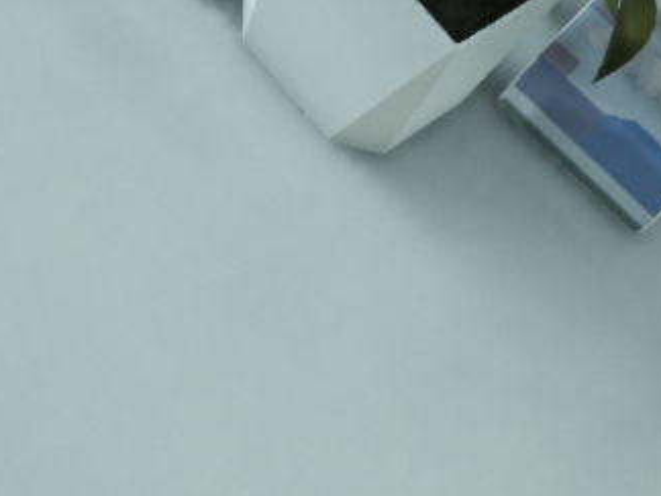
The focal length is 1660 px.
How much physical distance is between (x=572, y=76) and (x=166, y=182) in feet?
0.862

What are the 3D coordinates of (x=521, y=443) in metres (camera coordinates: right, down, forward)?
(0.107, 0.110, 0.926)

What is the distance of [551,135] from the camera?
1.033m

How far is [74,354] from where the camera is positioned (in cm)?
83.7

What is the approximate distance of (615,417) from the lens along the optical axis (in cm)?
96.5

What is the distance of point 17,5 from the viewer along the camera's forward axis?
929 millimetres

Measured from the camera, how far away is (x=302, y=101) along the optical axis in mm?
974

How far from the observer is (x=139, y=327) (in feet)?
2.822

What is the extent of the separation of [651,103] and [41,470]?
0.450 metres

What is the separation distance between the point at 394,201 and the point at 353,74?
8.4 cm

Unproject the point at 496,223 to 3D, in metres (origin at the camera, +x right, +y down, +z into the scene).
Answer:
(0.101, -0.015, 1.001)

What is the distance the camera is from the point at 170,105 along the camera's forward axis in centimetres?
94.0

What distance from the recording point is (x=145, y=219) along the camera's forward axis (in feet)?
2.936

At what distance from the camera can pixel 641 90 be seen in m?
1.022

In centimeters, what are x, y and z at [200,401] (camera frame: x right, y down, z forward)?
(-6.6, 7.8, 85.4)
